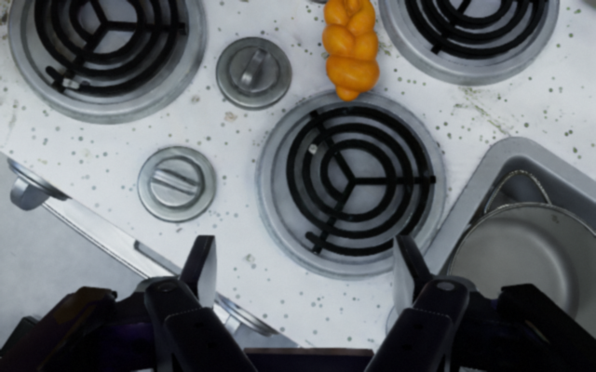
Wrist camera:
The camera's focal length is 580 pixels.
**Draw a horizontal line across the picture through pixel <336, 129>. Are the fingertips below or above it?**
below

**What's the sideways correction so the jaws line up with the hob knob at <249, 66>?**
left: 1.4 in

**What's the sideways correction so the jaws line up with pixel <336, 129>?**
right: 1.0 in

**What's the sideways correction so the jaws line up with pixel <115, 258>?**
left: 6.6 in

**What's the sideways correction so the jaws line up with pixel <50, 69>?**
left: 6.6 in

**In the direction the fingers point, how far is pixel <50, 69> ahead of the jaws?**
~7.9 in

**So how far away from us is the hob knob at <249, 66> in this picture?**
~15.4 in

